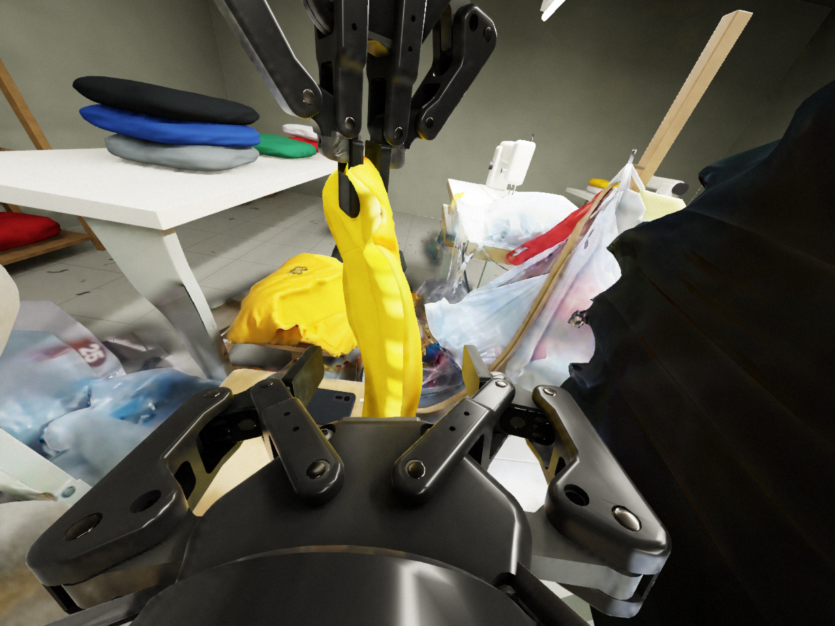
Q1. how much to move the arm left or right and up or down so it lines up with the spot at pixel (344, 167)
Give it in meters. Round it. Just the number. Use signs: + is right and up.
A1. -0.03, 0.11

Q2. From the jaws, how far left or right is the spot at pixel (597, 345)? Give it in meters. Round it. Just the number. Positive means right.
A2. 0.22

Q3. gripper has to go left to reach the spot at pixel (770, 148)?
A3. Nope

Q4. How much do I need to move up or down, in my own frame, to center the gripper on the spot at pixel (770, 148)? Give it in meters. Round it. Just the number. Count up as positive.
A4. 0.13

Q5. How far does the TCP still need to travel forward to reach the level of the spot at pixel (770, 148)? Give it in meters. Round it. Just the number.
A5. 0.04

Q6. How far ahead of your fingertips is the spot at pixel (597, 345), counting only the way the gripper faces? Give it in meters. Round it. Just the number.
A6. 0.11

